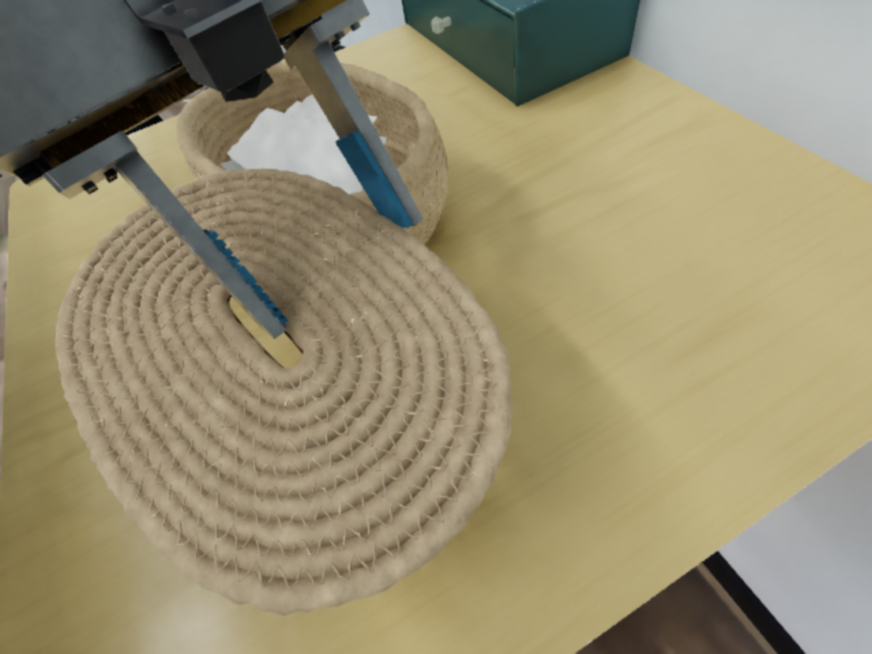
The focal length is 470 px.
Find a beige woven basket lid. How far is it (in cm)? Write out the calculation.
Location: (282, 461)
Opposite edges: (134, 518), (431, 250)
Size in the image = sqrt((431 - 134)^2 + (518 - 250)^2) = 400 px
Physical size ≈ 15.1 cm
Distance from the camera = focal length * physical size / size in the image = 470 * 15.1 / 400 = 17.7 cm
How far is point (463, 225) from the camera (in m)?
0.375
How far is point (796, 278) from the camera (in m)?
0.307
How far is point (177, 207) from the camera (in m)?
0.165
